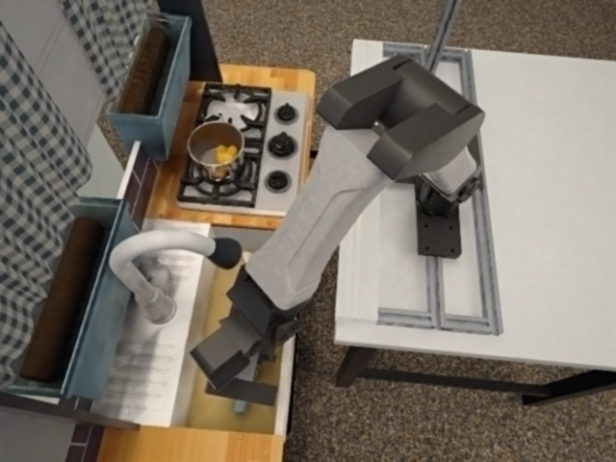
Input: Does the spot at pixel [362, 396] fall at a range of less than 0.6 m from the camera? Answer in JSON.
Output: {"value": false}
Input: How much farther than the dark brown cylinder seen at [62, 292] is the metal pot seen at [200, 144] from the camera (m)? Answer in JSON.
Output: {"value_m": 0.224}
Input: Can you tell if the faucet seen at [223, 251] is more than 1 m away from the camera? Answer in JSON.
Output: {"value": false}
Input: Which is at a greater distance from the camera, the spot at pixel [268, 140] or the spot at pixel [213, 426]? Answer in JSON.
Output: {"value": "spot at pixel [268, 140]"}
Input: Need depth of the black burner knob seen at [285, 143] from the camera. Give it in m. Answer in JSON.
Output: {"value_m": 0.806}
